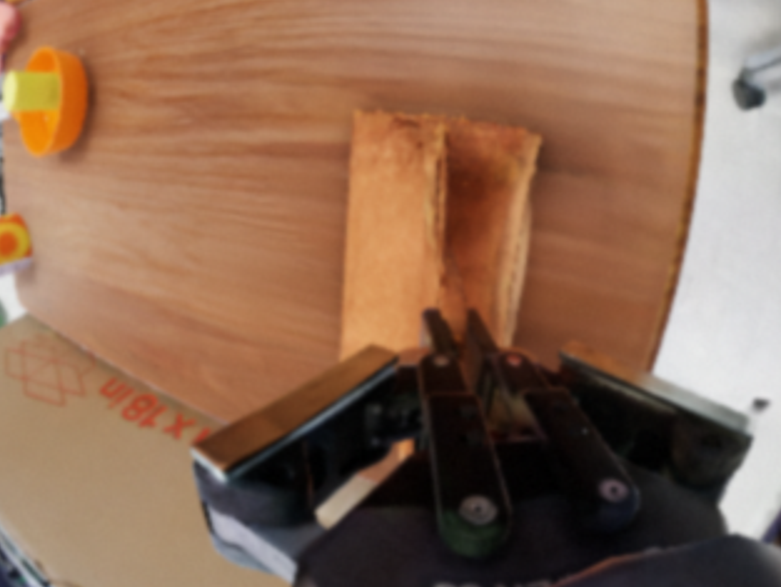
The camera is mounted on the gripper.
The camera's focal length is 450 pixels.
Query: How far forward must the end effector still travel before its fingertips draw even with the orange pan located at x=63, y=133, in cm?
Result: 14.4
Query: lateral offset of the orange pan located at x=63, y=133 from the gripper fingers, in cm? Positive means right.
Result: -26.0
